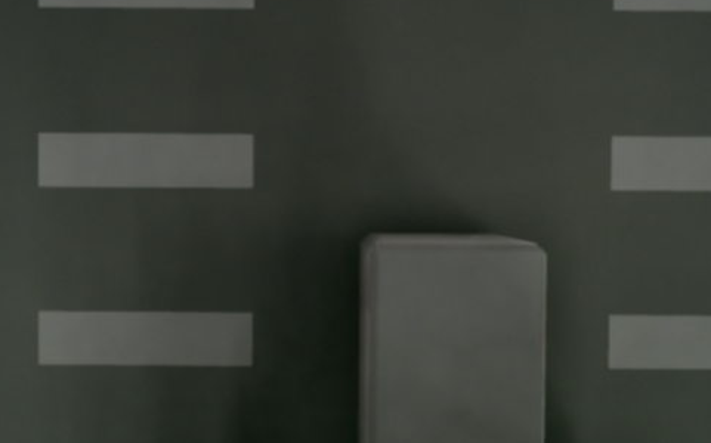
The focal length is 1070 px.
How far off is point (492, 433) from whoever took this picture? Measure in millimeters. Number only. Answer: 96
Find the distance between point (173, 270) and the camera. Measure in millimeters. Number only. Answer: 119
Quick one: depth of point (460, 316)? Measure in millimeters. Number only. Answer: 96
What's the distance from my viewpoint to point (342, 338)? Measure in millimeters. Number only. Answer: 120
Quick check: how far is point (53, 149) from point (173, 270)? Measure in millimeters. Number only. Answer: 19
